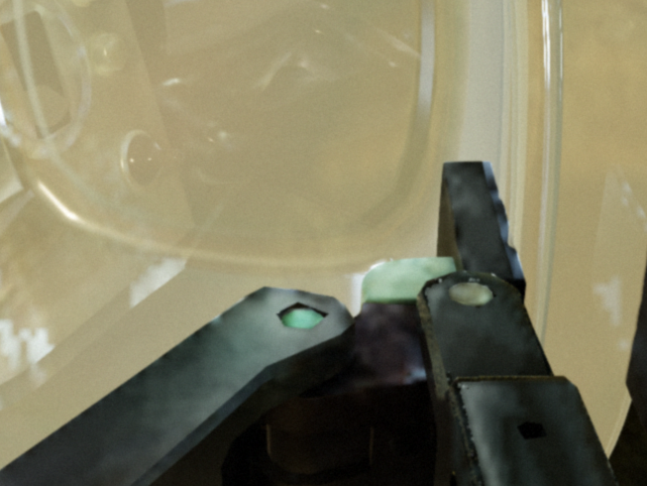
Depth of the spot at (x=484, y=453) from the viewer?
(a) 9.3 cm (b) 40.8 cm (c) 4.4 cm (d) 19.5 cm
(a) 9.3 cm
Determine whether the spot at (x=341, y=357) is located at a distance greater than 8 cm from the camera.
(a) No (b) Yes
(b) Yes
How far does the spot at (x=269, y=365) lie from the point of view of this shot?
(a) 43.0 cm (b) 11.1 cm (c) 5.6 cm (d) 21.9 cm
(b) 11.1 cm
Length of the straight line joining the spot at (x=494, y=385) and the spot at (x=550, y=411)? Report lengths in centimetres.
0.6 cm
